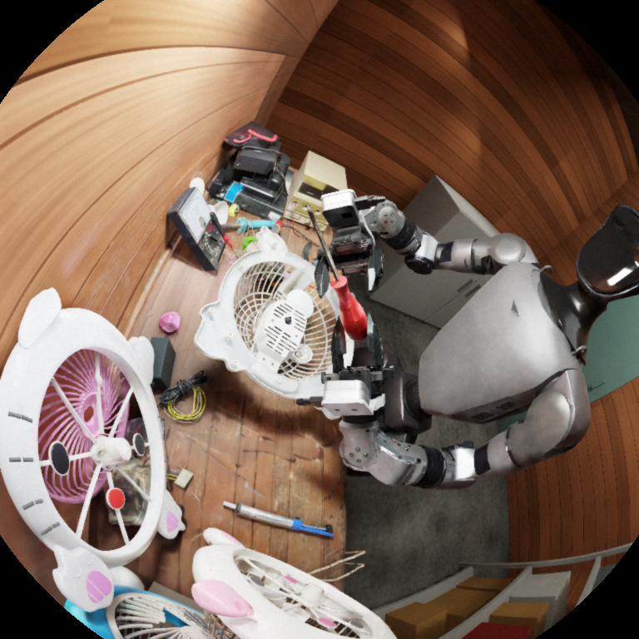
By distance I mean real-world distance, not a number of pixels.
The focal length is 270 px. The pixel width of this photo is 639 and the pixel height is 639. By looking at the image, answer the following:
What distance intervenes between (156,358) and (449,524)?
1.844 metres

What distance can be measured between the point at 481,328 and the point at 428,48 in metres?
1.583

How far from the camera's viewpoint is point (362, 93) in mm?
1095

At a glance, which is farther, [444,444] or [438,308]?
[438,308]

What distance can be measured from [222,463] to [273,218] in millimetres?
578

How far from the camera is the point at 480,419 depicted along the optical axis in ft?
1.188

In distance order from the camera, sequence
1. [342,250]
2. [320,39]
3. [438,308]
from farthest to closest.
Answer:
[438,308] → [320,39] → [342,250]

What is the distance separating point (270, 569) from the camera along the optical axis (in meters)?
0.262

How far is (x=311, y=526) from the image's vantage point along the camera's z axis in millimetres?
337

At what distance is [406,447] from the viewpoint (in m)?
0.307

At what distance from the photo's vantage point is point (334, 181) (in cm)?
64.0

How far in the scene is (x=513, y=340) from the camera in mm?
275

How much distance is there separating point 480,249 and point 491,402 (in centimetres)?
25.7

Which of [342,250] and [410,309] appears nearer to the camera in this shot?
[342,250]

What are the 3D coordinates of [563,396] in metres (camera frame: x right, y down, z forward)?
(0.269, 0.085, 0.196)

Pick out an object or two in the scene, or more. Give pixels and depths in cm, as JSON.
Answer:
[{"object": "white vented motor cover", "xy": [299, 308], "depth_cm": 49.3}, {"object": "white fan housing", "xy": [215, 326], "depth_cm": 33.3}, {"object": "red screwdriver", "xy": [358, 321], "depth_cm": 32.6}, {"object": "black analog multimeter", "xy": [195, 209], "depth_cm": 42.6}]

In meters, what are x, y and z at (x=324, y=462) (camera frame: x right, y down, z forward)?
(0.008, 0.251, 0.421)

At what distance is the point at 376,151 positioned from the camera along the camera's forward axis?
1.402 metres
